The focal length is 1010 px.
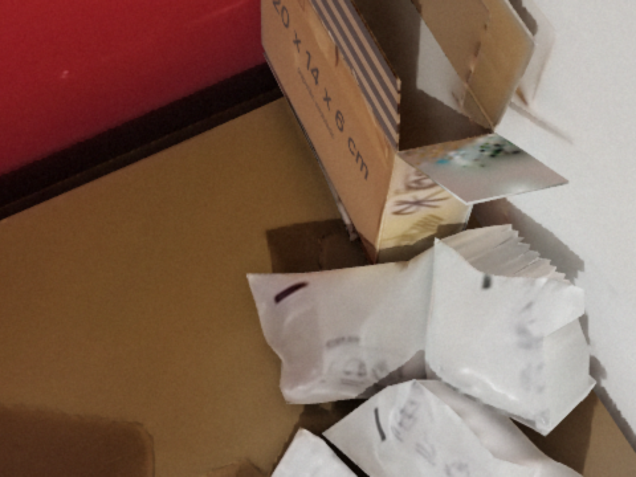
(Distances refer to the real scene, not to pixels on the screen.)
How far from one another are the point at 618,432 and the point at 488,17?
28.0 centimetres

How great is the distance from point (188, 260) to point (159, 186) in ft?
0.210

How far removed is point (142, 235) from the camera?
708mm

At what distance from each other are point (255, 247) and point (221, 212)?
36 mm

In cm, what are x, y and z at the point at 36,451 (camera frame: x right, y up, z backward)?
(-18.1, -13.7, -64.4)

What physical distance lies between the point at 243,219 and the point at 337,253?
7.2 cm

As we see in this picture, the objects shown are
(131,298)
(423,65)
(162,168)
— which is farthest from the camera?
(162,168)

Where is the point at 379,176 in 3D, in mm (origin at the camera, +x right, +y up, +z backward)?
(37, 37, -602)

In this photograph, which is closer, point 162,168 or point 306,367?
point 306,367

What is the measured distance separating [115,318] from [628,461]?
1.133 feet

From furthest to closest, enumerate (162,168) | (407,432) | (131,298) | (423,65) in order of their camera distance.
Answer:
1. (162,168)
2. (131,298)
3. (423,65)
4. (407,432)

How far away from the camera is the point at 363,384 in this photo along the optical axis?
62.2cm

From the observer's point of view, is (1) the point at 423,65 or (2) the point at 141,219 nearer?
(1) the point at 423,65

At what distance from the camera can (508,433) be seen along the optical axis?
0.585 metres

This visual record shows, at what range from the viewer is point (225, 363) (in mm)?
667

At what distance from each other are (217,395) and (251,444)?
39mm

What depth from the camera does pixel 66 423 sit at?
651 mm

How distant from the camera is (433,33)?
0.596m

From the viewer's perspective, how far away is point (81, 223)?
713 mm

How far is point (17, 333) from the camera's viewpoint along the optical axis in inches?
26.71

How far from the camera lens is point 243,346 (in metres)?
0.671

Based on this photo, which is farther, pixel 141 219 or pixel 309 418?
pixel 141 219

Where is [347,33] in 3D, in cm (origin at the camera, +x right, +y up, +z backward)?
(1.6, 11.3, -55.5)
